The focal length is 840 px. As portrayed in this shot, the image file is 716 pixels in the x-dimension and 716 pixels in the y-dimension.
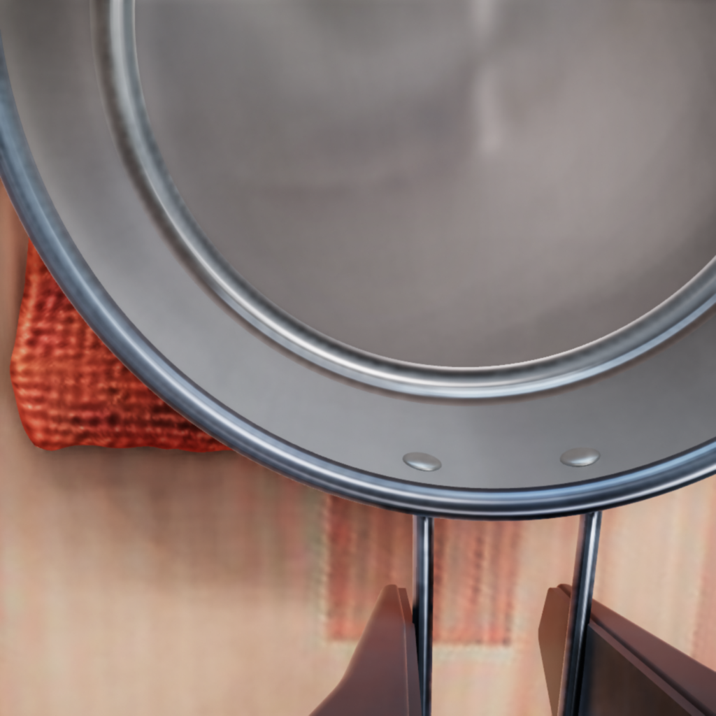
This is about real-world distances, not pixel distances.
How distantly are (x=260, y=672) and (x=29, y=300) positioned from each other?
72 mm

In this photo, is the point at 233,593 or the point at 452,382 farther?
the point at 233,593

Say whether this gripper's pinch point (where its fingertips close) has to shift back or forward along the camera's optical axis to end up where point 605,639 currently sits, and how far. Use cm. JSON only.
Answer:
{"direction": "back", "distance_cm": 2.7}

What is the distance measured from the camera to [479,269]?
0.109 metres

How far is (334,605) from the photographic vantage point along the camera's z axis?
14.0cm

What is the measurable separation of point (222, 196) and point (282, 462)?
3.8cm

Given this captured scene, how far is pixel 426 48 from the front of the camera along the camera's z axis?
0.102m

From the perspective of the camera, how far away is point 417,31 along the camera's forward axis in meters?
0.101

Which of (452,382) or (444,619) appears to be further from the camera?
(444,619)

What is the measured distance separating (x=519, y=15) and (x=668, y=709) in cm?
7.7

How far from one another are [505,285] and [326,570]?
0.058 meters

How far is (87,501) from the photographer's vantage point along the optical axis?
0.442 feet

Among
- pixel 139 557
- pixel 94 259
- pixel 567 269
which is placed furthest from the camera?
pixel 139 557

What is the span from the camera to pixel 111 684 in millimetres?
142

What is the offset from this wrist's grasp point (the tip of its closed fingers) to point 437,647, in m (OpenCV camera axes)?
(-0.001, 0.015, 0.028)

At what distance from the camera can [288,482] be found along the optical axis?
0.135 meters

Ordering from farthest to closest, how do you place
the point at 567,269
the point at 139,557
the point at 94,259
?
1. the point at 139,557
2. the point at 567,269
3. the point at 94,259

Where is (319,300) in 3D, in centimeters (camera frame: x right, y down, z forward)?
(-0.5, -0.7, 11.0)

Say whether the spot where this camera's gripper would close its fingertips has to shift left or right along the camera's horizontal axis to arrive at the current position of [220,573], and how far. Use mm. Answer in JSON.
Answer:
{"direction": "left", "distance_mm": 37}

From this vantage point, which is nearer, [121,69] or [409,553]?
[121,69]

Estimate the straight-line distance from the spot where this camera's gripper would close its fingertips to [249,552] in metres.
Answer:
0.040

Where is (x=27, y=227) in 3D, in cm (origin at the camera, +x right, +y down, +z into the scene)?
(-3.1, -1.2, 7.9)

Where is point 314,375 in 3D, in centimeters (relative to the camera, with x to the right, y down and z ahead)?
(-0.5, 0.2, 10.7)

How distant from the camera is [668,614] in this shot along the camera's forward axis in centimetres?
14.1

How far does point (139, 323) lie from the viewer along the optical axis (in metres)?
0.085

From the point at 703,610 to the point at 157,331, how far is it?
0.105m
